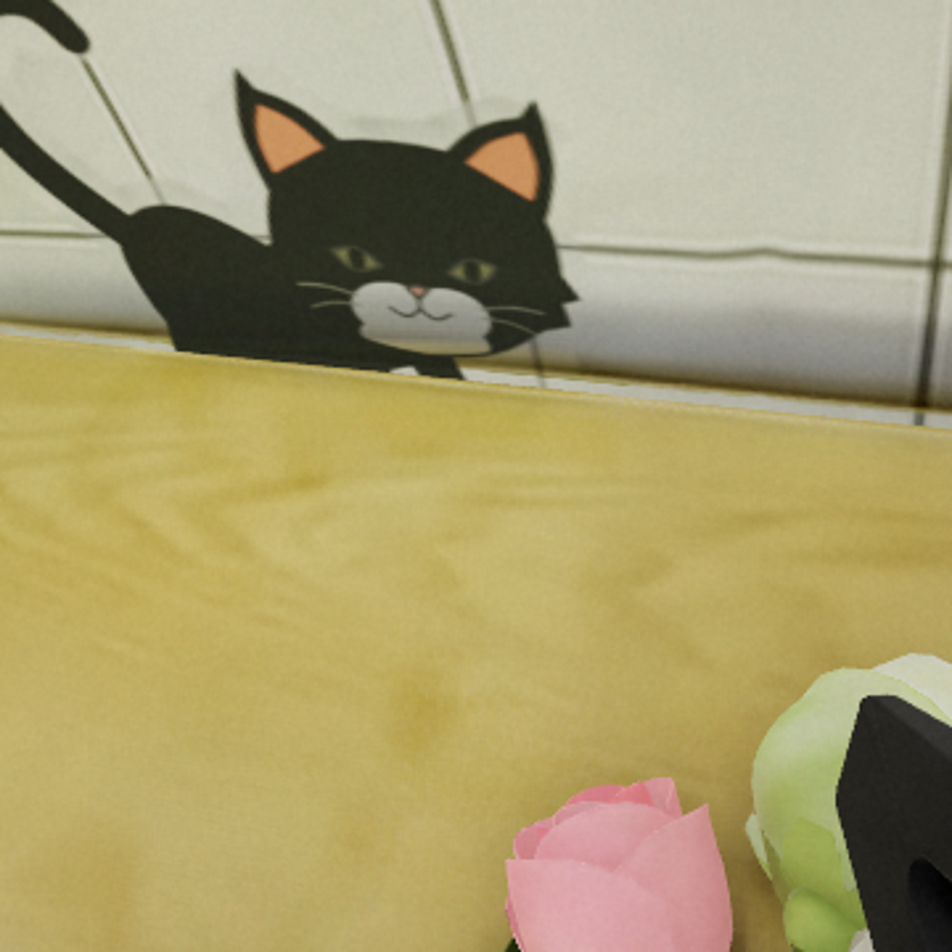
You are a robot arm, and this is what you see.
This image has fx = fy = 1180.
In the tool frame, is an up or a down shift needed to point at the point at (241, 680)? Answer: down
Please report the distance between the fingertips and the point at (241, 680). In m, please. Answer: 0.218 m
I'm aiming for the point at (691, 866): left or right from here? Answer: right
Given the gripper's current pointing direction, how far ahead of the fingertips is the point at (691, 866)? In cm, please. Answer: 6.7 cm
